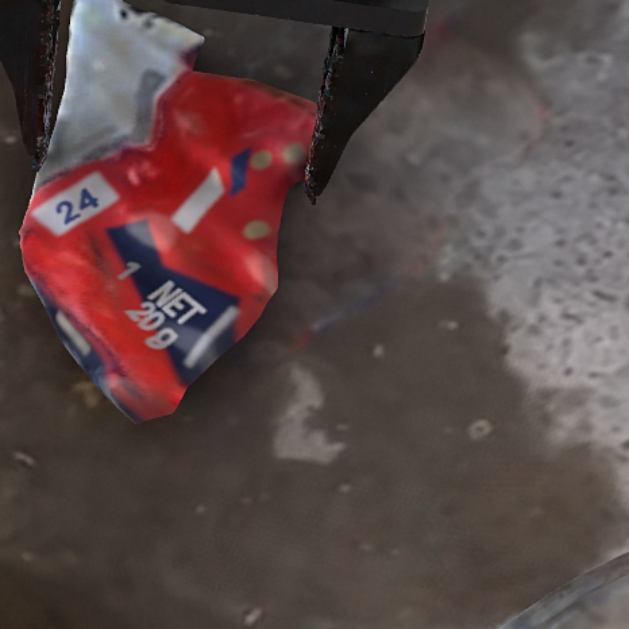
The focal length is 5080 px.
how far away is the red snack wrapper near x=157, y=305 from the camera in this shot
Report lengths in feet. roughly 4.6 feet
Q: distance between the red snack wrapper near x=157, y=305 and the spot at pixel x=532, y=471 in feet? roughly 0.4 feet
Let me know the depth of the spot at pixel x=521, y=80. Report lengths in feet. roughly 4.8 feet
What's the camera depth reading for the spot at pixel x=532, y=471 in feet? roughly 4.6 feet
